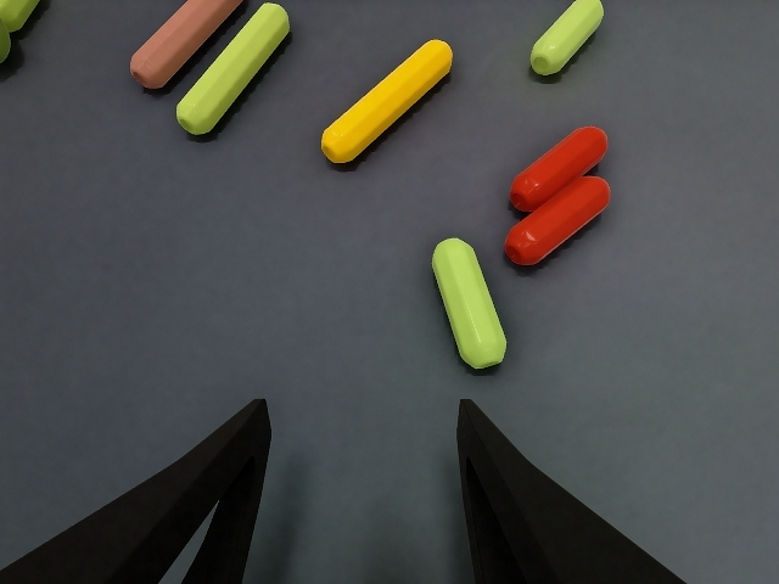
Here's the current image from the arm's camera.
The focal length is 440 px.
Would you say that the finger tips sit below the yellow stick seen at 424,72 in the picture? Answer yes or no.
Yes.
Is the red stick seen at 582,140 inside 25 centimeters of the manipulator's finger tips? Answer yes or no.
Yes.
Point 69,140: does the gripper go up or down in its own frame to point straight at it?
Up.
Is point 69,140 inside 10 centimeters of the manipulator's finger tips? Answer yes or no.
No.
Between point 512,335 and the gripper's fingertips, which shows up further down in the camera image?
The gripper's fingertips.
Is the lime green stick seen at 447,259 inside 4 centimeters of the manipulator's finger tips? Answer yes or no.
No.
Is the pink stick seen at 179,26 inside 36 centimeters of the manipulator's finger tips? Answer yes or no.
Yes.
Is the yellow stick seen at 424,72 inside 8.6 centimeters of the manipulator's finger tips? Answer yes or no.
No.
